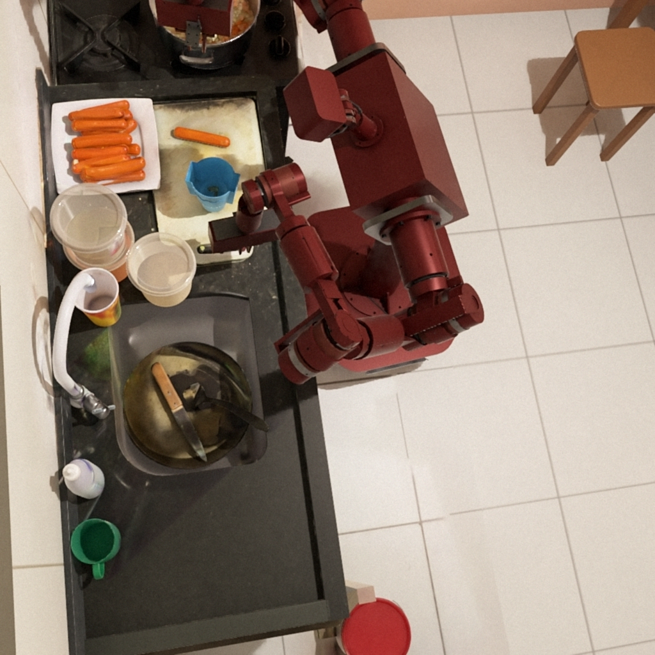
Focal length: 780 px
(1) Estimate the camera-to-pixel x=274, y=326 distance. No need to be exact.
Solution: about 166 cm
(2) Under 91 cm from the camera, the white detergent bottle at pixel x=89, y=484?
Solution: nope
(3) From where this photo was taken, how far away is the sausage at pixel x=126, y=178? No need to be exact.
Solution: about 167 cm
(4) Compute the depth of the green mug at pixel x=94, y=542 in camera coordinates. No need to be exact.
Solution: about 149 cm
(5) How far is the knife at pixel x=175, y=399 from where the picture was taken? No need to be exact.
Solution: about 169 cm
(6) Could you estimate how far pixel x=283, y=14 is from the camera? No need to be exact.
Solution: about 198 cm
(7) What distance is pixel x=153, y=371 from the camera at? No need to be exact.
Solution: about 171 cm
